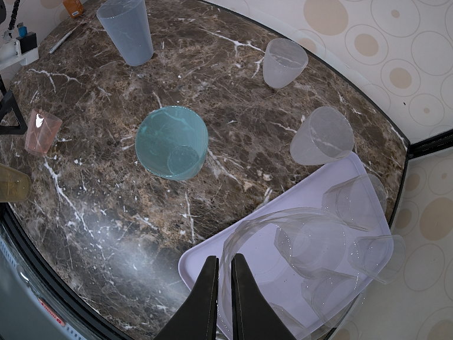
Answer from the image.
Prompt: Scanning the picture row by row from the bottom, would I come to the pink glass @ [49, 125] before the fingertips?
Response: No.

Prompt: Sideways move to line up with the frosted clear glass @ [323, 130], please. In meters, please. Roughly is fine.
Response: Approximately 0.16 m right.

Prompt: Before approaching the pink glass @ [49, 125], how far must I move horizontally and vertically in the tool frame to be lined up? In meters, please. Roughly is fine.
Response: Aligning the claw with the pink glass @ [49, 125] in the end effector's frame takes 0.32 m left and 0.05 m up.

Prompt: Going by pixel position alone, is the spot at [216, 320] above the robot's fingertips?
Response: No.

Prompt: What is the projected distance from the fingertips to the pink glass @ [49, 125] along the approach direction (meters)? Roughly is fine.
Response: Estimated 0.20 m.

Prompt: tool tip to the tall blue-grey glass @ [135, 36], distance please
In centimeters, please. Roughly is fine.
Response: It's 36 cm.

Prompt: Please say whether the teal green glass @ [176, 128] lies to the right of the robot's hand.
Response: no

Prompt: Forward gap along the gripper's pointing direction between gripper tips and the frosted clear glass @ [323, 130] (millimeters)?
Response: The frosted clear glass @ [323, 130]: 227 mm.

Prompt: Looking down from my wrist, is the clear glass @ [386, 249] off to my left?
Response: no

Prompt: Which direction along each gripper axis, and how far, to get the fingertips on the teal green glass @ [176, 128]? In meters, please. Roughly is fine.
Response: Shift 0.07 m left, 0.02 m up and 0.19 m forward.

